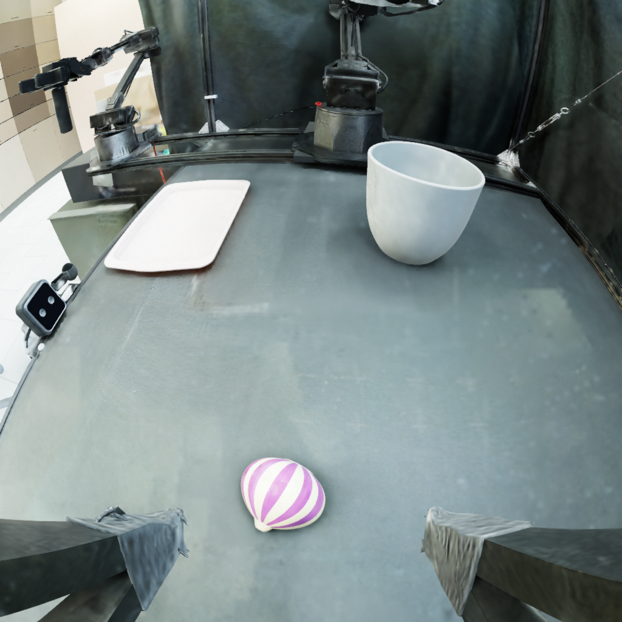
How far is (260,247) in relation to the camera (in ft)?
1.166

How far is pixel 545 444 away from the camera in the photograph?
0.194 metres

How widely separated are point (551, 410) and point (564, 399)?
2.4 cm

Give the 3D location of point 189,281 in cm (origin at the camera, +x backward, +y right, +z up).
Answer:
(-31.5, -12.8, 3.1)

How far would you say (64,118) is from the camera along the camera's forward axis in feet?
1.242

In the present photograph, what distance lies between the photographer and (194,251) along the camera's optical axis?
13.63 inches

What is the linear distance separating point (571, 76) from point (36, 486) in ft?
3.245

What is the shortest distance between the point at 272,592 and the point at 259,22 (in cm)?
92.2

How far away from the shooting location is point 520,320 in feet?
0.939

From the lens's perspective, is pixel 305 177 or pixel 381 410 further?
pixel 305 177

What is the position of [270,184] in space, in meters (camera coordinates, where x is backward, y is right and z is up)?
(-0.471, -0.064, 0.200)

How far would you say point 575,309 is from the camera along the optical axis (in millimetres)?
300

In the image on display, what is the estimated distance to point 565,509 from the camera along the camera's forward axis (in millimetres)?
153

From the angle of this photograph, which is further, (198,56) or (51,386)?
(198,56)

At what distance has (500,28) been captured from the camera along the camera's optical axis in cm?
40.5

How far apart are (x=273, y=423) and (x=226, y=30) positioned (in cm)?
79.6

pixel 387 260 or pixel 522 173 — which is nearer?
pixel 387 260

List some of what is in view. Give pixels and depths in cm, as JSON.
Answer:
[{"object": "tray", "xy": [182, 218], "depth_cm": 39.9}, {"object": "container", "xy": [424, 192], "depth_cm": 25.0}]
